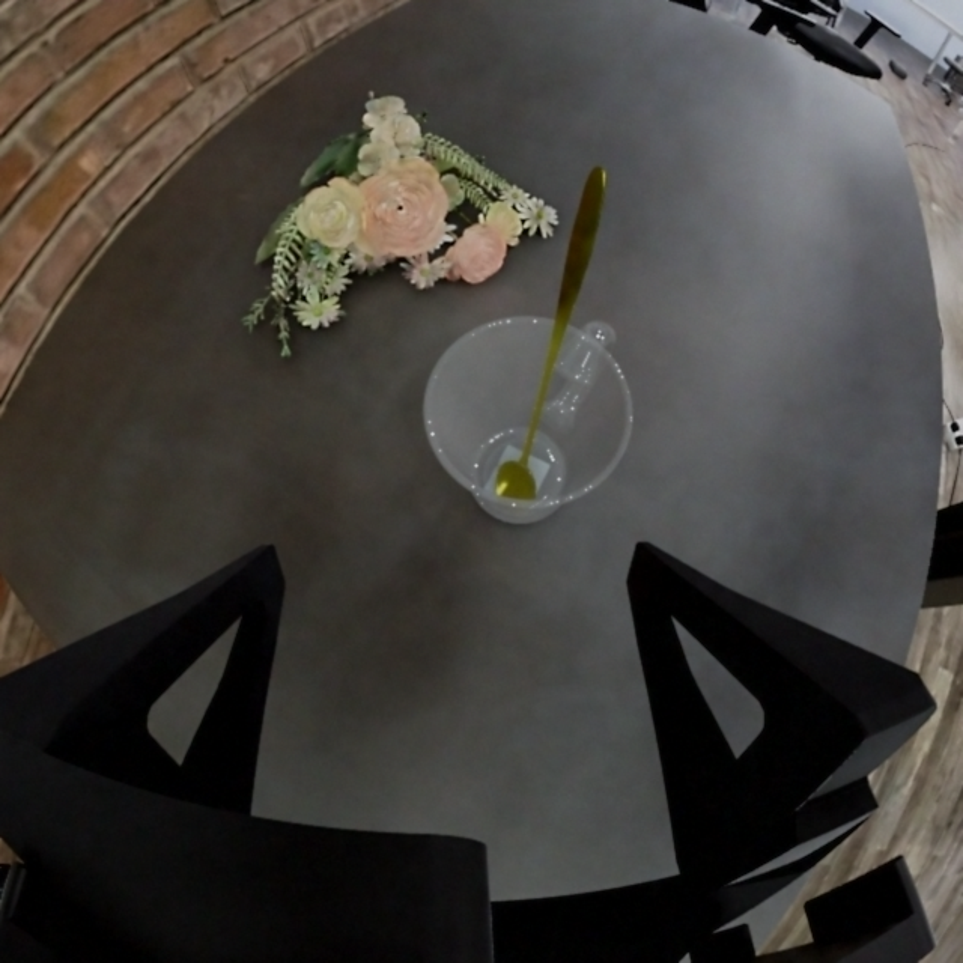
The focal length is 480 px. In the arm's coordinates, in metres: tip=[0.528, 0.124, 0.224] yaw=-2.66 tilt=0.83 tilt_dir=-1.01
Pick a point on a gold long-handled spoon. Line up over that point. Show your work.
Gold long-handled spoon: pixel (575, 268)
Going straight down, the gripper lands at: (480, 589)
Error right in the picture ≈ 0.042 m
Error up in the picture ≈ 0.111 m
Picture right, in the arm's axes = (cos(yaw), sin(yaw)) = (cos(-2.66), sin(-2.66)) = (-0.886, -0.463)
Picture up, in the arm's axes = (-sin(yaw), cos(yaw)) = (0.463, -0.886)
Move = error right × picture right + error up × picture up = 0.042 × (-0.886, -0.463) + 0.111 × (0.463, -0.886) = (0.014, -0.118) m
Goal = tip + move = (0.528, 0.124) + (0.014, -0.118) = (0.542, 0.006) m
Length of the move = √(0.014² + (-0.118)²) = 0.119 m
Lined up before moving (within 0.02 m)? 0.119 ≥ 0.02, so no
